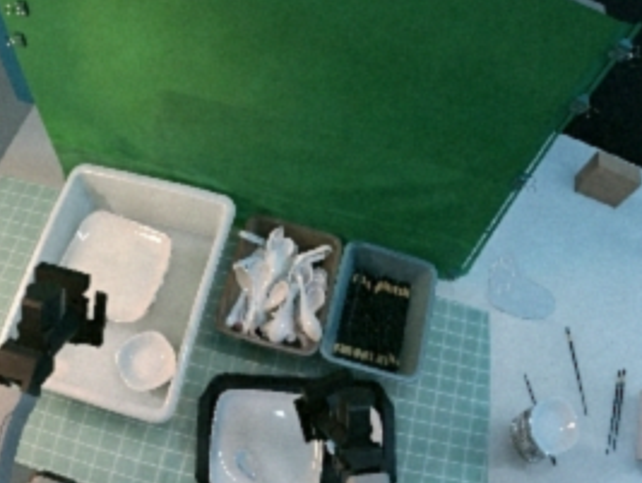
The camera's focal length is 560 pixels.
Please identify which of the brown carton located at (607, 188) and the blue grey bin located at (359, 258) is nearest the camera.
Closer: the blue grey bin
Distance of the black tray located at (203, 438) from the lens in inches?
Somewhere near 43.5 inches.
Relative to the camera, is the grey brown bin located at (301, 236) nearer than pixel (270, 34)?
No
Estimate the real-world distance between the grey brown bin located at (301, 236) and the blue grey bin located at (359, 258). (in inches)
5.8 inches
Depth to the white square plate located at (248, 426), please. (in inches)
The white square plate located at (248, 426) sits about 45.4 inches away.
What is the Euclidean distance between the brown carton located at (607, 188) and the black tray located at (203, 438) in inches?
I'd say 52.5 inches.
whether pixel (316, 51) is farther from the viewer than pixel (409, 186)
No
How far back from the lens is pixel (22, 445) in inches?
41.9 inches from the camera.
